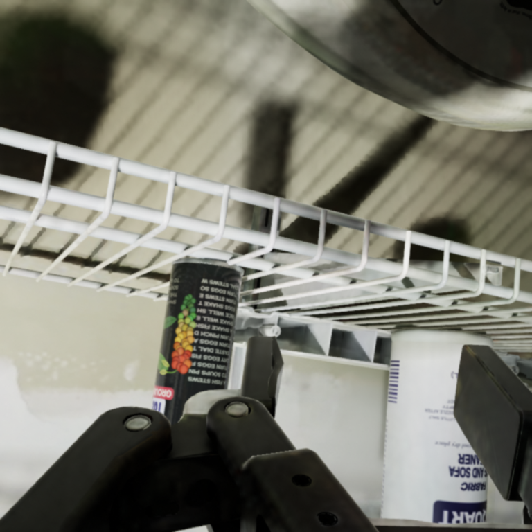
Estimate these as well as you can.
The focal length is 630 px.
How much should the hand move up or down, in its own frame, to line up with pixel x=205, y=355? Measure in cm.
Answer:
It's 6 cm down.
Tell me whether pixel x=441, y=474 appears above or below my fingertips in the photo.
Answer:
Pixel x=441, y=474 appears below the fingertips in the photo.
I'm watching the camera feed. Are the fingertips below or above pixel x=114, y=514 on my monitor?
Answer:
The fingertips appear above pixel x=114, y=514 in the picture.
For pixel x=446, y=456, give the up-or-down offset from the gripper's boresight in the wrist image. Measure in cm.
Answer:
It's 19 cm down.
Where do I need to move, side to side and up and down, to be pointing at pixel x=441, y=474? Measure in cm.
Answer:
Roughly 10 cm right and 21 cm down.
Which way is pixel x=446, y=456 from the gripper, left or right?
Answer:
Hmm, right.
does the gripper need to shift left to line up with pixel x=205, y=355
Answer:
yes
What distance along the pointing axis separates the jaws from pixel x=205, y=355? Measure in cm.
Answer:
Still 14 cm.
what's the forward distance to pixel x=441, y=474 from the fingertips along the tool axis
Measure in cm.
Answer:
Something like 25 cm.
